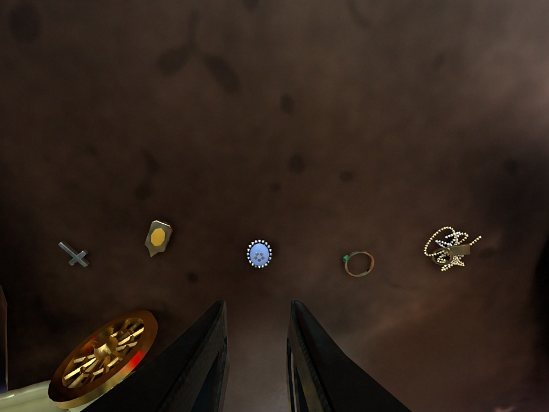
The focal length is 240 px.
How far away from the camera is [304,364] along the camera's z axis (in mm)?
52

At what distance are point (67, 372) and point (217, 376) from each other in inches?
4.52

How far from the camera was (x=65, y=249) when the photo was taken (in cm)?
13.8

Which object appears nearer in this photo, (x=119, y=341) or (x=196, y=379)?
(x=196, y=379)

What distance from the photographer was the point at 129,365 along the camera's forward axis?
118mm

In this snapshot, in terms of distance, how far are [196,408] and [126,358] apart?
8.0 centimetres

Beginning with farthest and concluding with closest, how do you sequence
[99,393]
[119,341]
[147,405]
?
[119,341]
[99,393]
[147,405]

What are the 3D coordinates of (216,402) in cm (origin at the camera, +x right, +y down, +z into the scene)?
(-1.7, 5.7, 6.8)

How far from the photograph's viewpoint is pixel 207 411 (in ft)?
0.216

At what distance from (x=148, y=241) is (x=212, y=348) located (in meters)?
0.096

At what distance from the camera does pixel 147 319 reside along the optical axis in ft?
0.475

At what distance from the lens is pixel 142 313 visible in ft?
0.500

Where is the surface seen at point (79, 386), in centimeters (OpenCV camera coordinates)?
(-11.7, 10.9, 13.9)

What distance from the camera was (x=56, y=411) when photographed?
0.120 m

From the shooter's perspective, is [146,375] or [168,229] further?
[168,229]

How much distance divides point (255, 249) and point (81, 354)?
0.121 meters

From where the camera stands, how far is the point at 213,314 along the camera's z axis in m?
0.074
